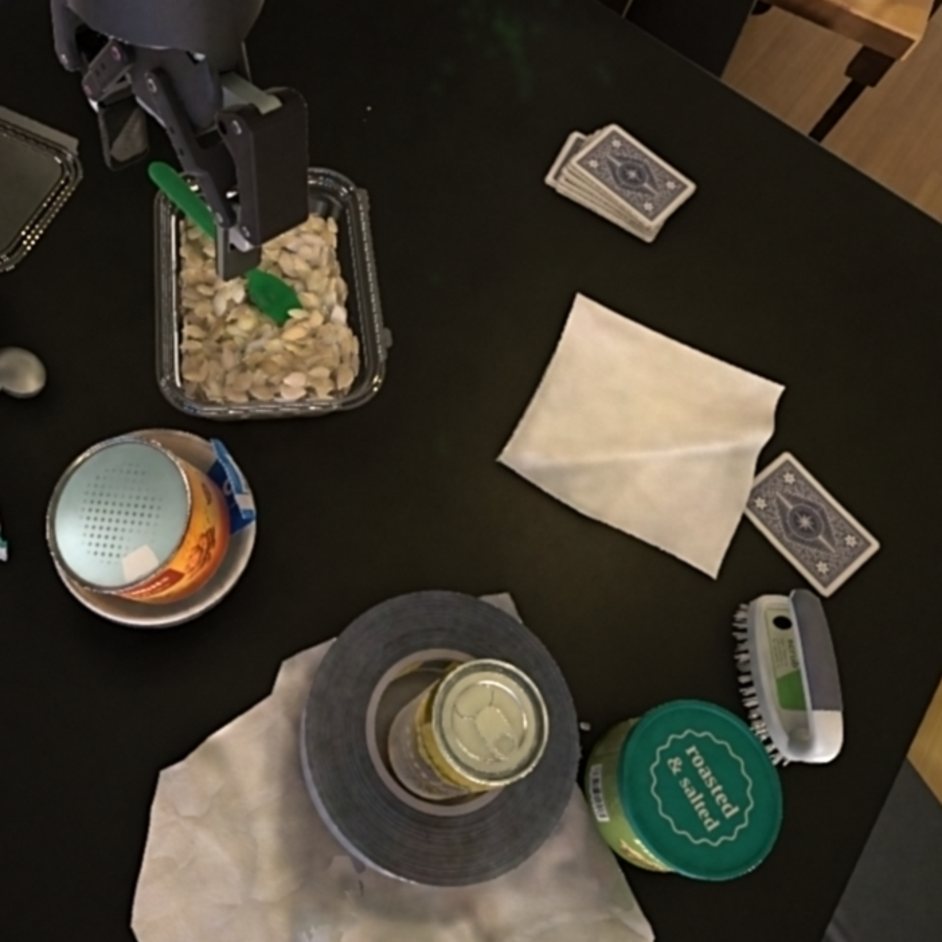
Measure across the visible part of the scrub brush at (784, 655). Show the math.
Actual size: about 10.0 cm
Edges: (772, 595), (805, 761)
Size in the image = sqrt((805 - 772)^2 + (761 - 595)^2) = 169 px
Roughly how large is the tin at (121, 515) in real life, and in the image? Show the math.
Actual size: about 10.2 cm
Edges: (58, 483), (220, 565)
Size in the image = sqrt((220 - 58)^2 + (565 - 483)^2) = 182 px
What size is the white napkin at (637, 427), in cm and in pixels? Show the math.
Actual size: about 16.4 cm
Edges: (541, 381), (752, 483)
Size in the image = sqrt((752 - 541)^2 + (483 - 381)^2) = 234 px
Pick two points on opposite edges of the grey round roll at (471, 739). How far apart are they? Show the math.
Actual size: about 15.8 cm
Edges: (300, 739), (579, 739)
Size in the image = 579 - 300 = 279 px
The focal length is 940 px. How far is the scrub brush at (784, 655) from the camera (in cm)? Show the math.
Distance = focal length * actual size / size in the image = 940 * 10.0 / 169 = 55.6 cm
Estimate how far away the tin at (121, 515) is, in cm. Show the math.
Distance = focal length * actual size / size in the image = 940 * 10.2 / 182 = 52.7 cm
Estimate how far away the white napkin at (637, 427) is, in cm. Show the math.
Distance = focal length * actual size / size in the image = 940 * 16.4 / 234 = 65.9 cm
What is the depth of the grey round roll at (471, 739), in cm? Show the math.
Distance = focal length * actual size / size in the image = 940 * 15.8 / 279 = 53.2 cm
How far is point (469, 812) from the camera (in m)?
0.506
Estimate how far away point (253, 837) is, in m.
0.533
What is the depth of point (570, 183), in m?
0.766
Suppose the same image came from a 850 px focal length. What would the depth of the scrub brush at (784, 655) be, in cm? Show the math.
Distance = focal length * actual size / size in the image = 850 * 10.0 / 169 = 50.3 cm
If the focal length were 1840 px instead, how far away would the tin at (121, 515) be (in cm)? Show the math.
Distance = focal length * actual size / size in the image = 1840 * 10.2 / 182 = 103.1 cm
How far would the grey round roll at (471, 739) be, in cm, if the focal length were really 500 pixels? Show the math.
Distance = focal length * actual size / size in the image = 500 * 15.8 / 279 = 28.3 cm
